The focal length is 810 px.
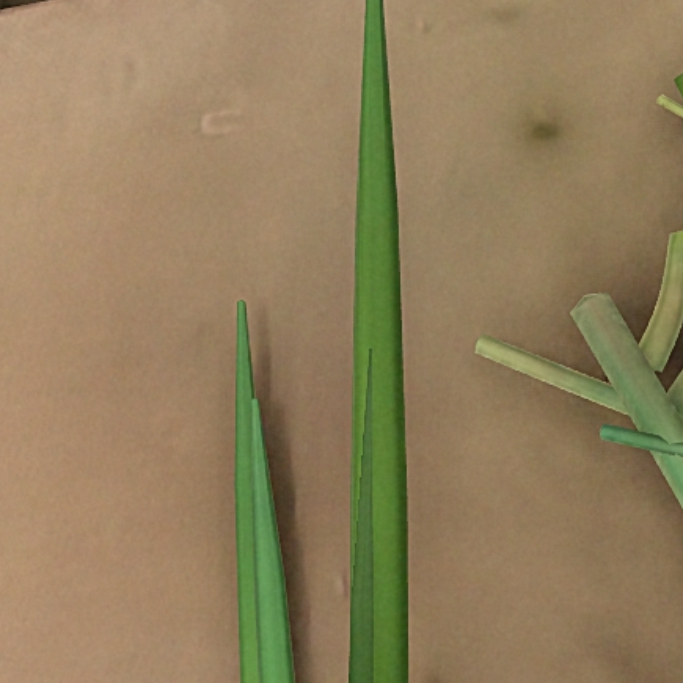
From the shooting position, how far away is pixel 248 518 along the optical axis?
0.14 meters

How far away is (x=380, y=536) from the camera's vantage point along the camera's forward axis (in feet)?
0.26

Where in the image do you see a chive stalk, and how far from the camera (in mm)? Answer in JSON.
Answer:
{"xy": [377, 617], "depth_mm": 79}

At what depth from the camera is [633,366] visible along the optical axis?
111 millimetres

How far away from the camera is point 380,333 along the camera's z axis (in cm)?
8.0

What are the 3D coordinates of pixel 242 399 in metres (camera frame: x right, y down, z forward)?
(-0.016, 0.009, 0.141)

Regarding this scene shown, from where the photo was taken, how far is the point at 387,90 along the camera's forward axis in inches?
3.19

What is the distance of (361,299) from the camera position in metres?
0.08

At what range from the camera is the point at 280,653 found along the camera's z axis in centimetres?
13.8

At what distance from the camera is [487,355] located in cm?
13.0

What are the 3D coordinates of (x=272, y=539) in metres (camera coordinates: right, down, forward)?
(-0.011, 0.032, 0.139)
